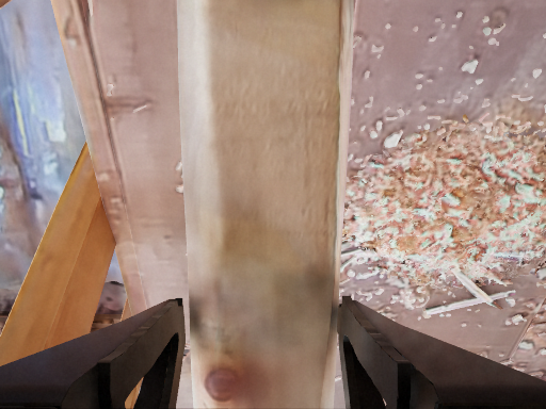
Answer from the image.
> From the camera's point of view, is the spot at pixel <288, 96> more than 26 cm away?
no
> Let me know the depth of the spot at pixel <400, 11>. In centimetres, please. Roughly is fine.
27 cm
> I need to know: is the spot at pixel <98, 132> nearer the camera than the spot at pixel <510, 353> is?
yes
> Determine whether the spot at pixel <525, 235> is positioned at a distance of less than 50 cm from the camera.
yes
> What's the distance from my viewpoint to the spot at pixel <326, 352> (centimetres)? Roughly is fine.
15 cm
